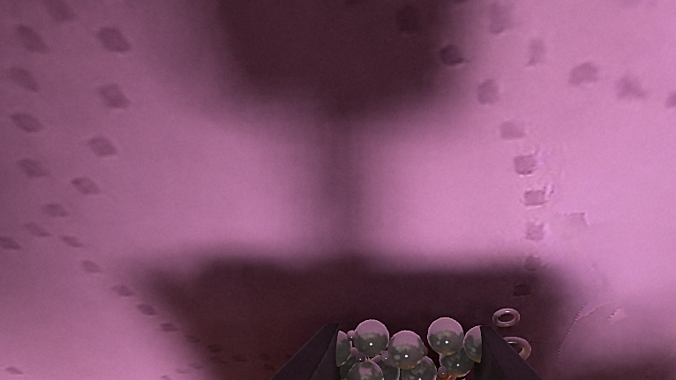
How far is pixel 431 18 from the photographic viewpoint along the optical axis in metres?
0.07

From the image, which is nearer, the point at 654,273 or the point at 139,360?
the point at 654,273

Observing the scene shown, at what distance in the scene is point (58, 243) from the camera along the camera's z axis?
4.33 inches

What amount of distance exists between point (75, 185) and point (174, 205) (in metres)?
0.02

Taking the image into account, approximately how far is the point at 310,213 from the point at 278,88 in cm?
2.7

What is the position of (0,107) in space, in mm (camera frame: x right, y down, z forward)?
(-57, -14, 90)

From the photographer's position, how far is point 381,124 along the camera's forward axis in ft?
0.27

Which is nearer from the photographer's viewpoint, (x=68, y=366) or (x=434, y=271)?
(x=434, y=271)

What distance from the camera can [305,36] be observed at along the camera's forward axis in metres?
0.07

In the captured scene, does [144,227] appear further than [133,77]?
Yes

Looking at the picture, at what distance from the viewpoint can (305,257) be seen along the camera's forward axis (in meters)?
0.10

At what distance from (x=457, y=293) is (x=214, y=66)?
0.230 ft

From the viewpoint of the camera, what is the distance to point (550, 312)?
10.6 centimetres

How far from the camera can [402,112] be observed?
8.0cm

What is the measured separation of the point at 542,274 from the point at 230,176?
0.07 metres

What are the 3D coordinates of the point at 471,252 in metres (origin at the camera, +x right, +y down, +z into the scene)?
(0.030, 0.014, 0.097)

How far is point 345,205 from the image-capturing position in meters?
0.09

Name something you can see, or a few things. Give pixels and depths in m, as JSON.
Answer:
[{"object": "pearl bracelet", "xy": [371, 378], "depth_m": 0.097}]
